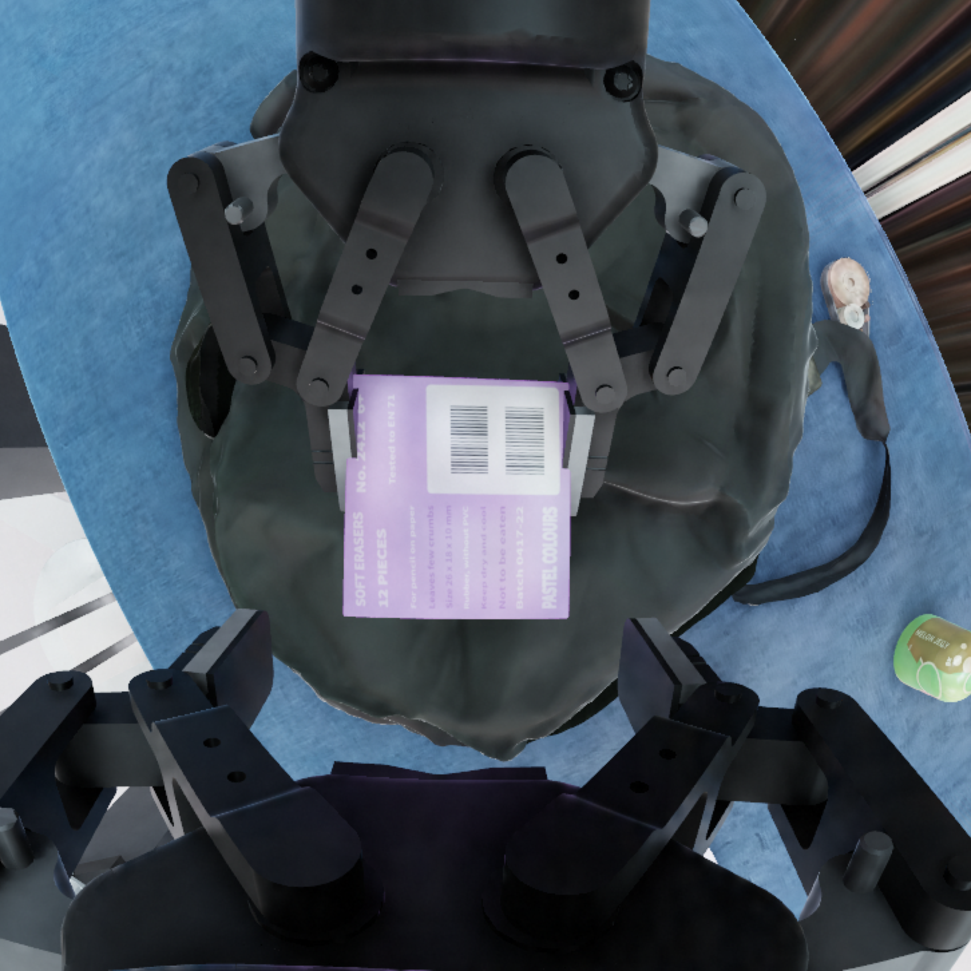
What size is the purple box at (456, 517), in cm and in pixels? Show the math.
Real span: about 6.6 cm
Edges: (456, 377), (456, 619)
Apparent span = 619 - 377 = 242 px
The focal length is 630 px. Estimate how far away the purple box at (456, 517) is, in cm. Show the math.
Distance from the camera = focal length * real span / apparent span = 630 * 6.6 / 242 = 17.2 cm
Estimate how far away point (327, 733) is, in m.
0.365
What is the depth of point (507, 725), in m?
0.281
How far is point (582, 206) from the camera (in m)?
0.127
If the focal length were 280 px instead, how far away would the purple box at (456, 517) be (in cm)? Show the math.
Distance from the camera = focal length * real span / apparent span = 280 * 6.6 / 242 = 7.6 cm
